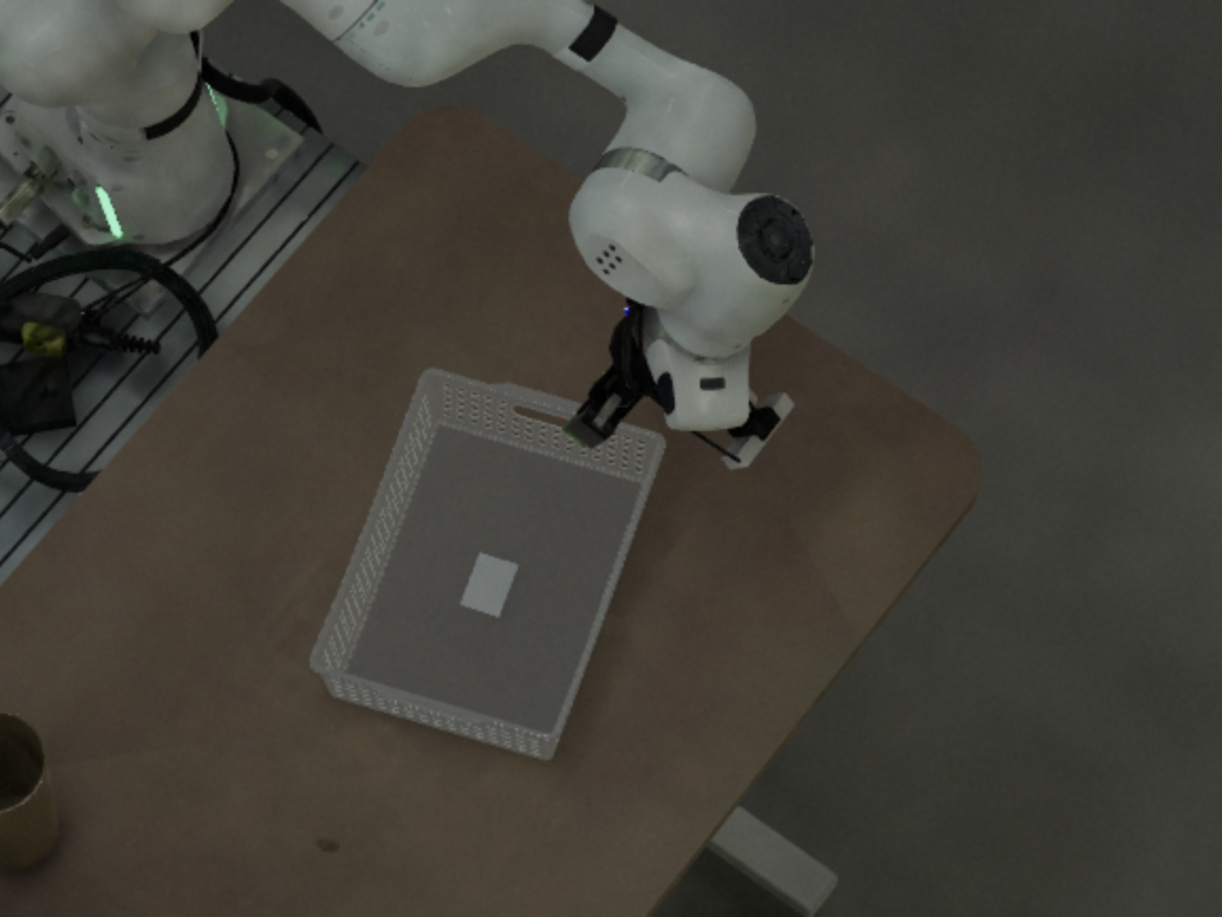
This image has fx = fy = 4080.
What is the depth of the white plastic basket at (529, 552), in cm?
335.0
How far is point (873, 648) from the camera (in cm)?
431.3
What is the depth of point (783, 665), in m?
3.34
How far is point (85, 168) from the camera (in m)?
3.60
